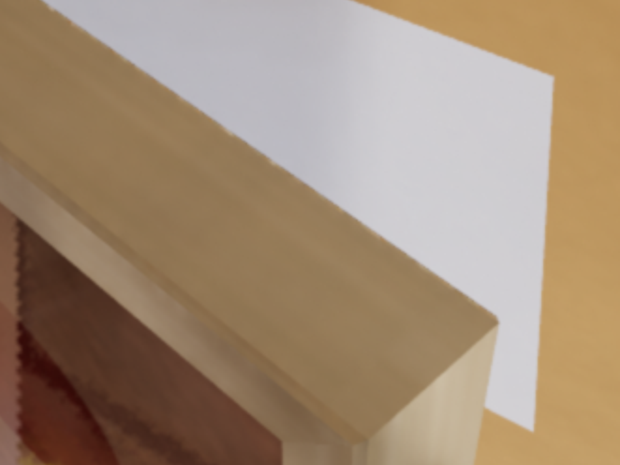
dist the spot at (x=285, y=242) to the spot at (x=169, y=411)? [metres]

0.04

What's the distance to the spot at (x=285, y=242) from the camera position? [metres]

0.12

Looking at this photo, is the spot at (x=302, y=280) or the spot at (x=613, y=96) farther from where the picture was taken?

spot at (x=613, y=96)

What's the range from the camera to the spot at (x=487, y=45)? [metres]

0.19

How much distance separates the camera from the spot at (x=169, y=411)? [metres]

0.15

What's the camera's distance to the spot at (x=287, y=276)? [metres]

0.12

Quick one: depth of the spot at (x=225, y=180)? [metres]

0.13

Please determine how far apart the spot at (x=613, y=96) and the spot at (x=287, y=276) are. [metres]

0.08

